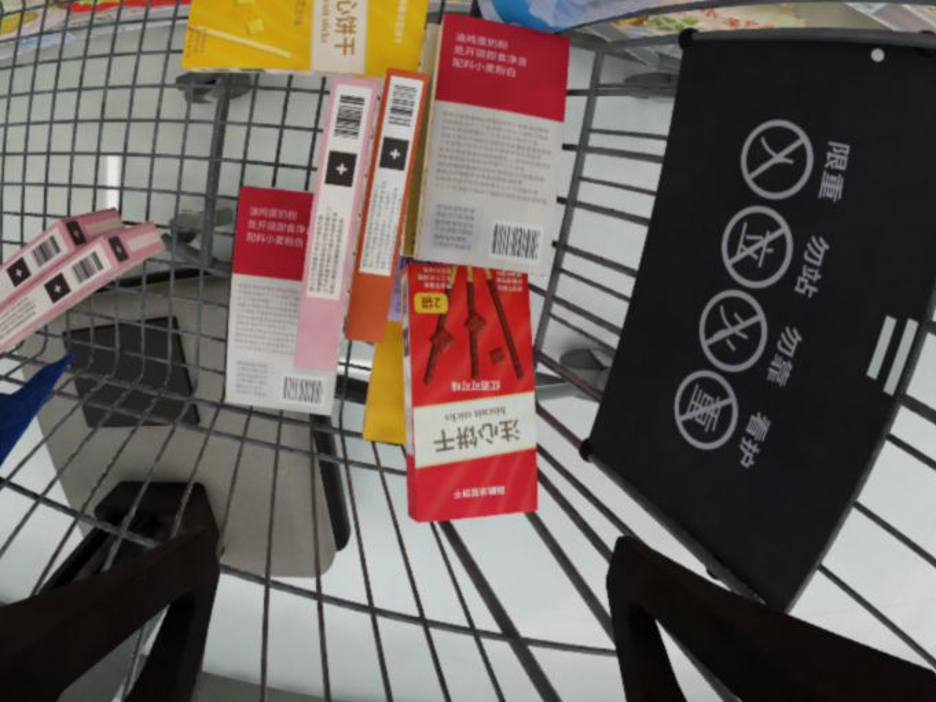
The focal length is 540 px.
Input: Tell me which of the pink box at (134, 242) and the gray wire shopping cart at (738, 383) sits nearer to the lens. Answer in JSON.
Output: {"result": "gray wire shopping cart"}
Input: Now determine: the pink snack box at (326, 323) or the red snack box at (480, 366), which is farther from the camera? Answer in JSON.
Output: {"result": "red snack box"}
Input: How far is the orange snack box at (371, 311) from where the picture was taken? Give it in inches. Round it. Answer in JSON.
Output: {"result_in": 12}
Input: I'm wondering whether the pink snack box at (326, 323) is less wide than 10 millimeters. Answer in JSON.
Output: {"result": false}
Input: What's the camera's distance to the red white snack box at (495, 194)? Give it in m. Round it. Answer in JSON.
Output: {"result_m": 0.30}
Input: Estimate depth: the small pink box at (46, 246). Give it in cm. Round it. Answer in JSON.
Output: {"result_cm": 27}
